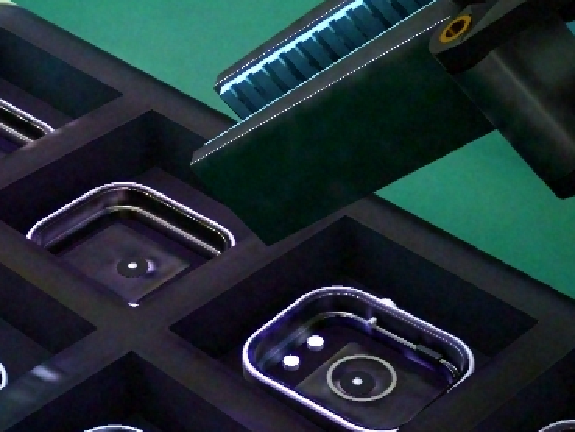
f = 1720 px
Need depth of pixel (351, 125) from the camera. Measure in millimetres. Digits only.
311
Of pixel (391, 379) and pixel (561, 69), which has the smaller depth?
pixel (561, 69)
Report the depth value at pixel (47, 214). Measure in millimetres. Digits only.
500
Find the distance between pixel (24, 258) and the camera. Measure in millimetres. Digits only.
456
Does pixel (320, 21) or pixel (524, 334) sit farther from the camera?
pixel (524, 334)
Give an estimate of the distance between pixel (561, 69) and pixel (391, 379). Measure in millimetres. Digits only.
169
